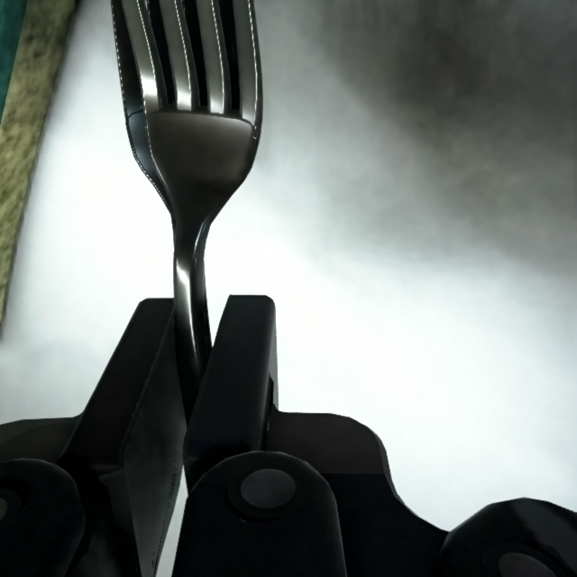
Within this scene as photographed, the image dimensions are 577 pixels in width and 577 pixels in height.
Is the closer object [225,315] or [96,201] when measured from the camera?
[225,315]

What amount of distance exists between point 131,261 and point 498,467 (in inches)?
3.97

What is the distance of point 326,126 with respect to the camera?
0.345 ft

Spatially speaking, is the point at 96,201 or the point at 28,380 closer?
the point at 96,201

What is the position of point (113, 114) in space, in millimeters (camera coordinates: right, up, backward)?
(-38, 37, -115)

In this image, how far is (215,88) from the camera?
0.063 metres

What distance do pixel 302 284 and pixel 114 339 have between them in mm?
54

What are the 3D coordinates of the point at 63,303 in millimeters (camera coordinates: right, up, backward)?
(-58, -4, -139)

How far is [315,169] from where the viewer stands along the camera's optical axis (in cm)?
10.9

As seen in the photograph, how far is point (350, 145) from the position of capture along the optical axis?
0.106m

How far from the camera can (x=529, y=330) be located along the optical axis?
4.43 inches

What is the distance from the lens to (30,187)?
12.7cm

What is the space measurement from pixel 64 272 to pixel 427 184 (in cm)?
9.0

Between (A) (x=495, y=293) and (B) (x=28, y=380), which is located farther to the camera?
(B) (x=28, y=380)

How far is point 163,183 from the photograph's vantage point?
69mm

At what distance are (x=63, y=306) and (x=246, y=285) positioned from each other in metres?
0.052

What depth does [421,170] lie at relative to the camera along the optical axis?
0.343 ft

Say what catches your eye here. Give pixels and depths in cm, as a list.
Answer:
- fork (220,160): 6.6 cm
